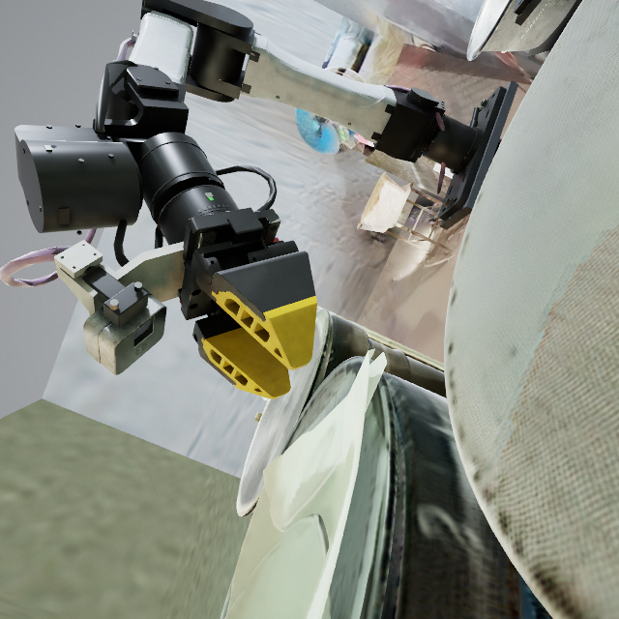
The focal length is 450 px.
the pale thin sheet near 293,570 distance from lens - 0.32 m
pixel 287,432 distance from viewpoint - 0.69 m
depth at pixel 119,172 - 0.29 m
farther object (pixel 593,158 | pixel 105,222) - pixel 105,222
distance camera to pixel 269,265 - 0.26 m
